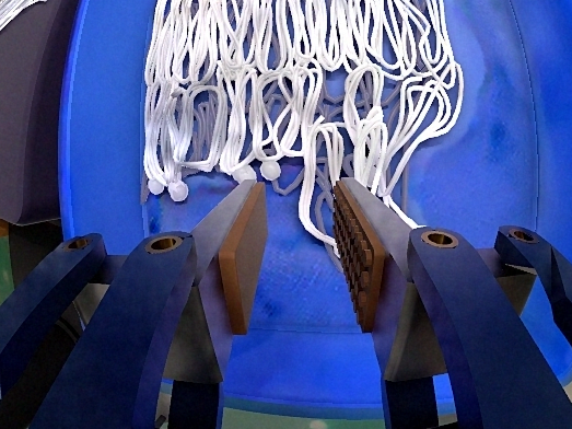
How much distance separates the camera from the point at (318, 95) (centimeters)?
20.5
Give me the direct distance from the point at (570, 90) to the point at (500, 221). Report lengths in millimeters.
129
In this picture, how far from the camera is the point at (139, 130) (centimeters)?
23.9
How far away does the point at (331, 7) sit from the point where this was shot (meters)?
0.190
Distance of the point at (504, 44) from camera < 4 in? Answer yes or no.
No.
